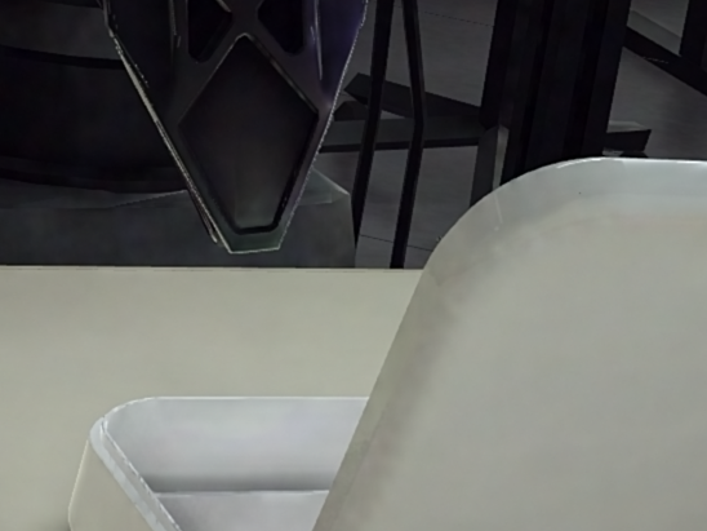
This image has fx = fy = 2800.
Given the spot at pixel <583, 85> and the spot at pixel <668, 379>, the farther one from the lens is the spot at pixel <583, 85>.
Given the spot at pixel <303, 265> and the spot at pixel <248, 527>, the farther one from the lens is the spot at pixel <303, 265>.
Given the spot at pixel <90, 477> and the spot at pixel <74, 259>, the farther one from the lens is the spot at pixel <74, 259>.
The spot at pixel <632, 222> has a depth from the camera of 0.308 meters.
